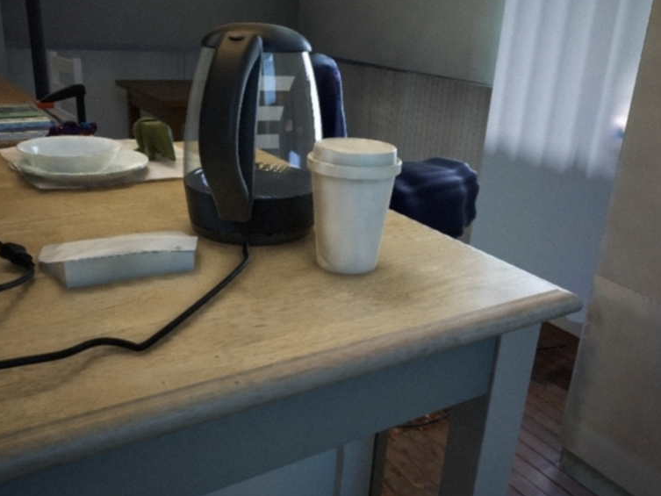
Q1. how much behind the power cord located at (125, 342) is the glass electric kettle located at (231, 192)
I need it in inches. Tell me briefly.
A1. About 5.9 in further away.

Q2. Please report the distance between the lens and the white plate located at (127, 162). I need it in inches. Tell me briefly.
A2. About 36.9 in from the camera.

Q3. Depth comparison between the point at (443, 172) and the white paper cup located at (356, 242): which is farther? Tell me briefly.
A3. Farther: the point at (443, 172)

